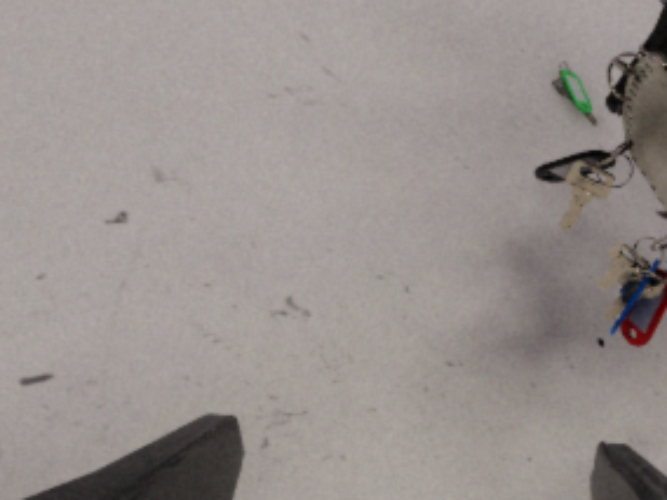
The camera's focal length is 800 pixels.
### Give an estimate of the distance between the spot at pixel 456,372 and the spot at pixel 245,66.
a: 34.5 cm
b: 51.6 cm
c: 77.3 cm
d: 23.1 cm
d

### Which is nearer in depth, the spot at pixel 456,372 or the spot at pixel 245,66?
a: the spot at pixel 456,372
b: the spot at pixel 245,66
a

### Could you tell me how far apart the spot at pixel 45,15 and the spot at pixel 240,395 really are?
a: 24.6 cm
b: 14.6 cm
a

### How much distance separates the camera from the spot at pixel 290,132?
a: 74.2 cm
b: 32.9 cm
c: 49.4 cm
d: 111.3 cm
c

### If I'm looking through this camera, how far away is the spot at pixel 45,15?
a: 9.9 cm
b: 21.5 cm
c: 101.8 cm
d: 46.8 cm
d

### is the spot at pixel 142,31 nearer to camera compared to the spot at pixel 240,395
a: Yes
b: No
b

